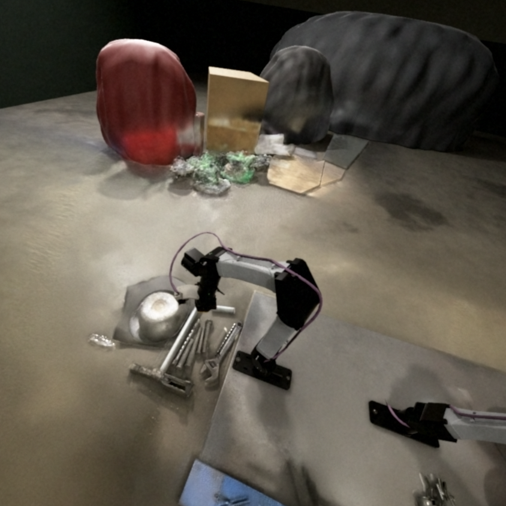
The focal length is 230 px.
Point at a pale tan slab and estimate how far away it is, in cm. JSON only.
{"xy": [288, 169], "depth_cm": 196.1}
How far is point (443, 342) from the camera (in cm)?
97.9
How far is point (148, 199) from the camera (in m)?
1.437
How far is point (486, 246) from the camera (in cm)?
155.2
